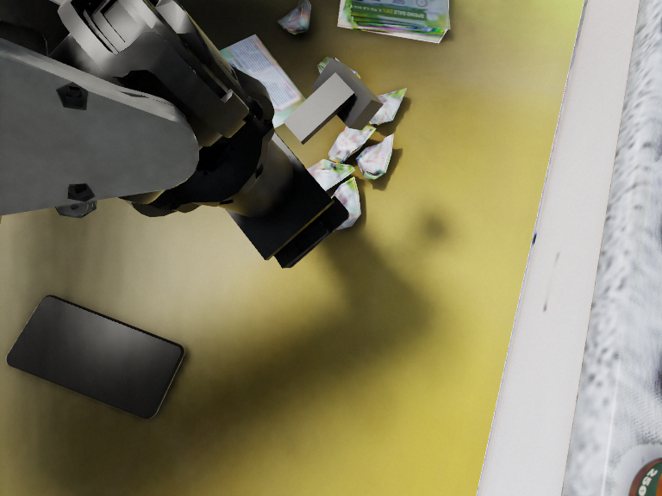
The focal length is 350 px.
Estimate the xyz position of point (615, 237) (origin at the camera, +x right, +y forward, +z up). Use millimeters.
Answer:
(226, 282, 9)

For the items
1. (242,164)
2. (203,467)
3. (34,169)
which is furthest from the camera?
(203,467)

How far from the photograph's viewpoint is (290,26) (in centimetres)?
49.0

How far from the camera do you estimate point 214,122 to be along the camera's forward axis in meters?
0.13

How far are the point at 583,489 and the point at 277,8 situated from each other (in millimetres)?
622

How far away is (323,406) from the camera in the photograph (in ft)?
1.23

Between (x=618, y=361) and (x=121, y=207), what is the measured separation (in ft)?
1.60

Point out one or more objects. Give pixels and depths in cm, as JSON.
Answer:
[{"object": "phone", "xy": [64, 340], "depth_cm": 36.1}, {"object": "crumpled paper", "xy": [290, 24], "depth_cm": 49.2}]

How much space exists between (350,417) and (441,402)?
0.332 ft

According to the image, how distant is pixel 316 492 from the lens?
352 mm

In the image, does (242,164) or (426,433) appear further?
(426,433)

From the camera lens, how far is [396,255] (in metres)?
0.42

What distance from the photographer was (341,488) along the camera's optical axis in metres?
0.35

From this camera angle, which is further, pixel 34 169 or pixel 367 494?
pixel 367 494

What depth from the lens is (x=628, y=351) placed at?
239 mm

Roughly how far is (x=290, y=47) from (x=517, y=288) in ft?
1.44

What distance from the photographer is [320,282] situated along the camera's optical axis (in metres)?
0.41

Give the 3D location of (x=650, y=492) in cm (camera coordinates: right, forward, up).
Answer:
(18.5, 20.5, -14.1)
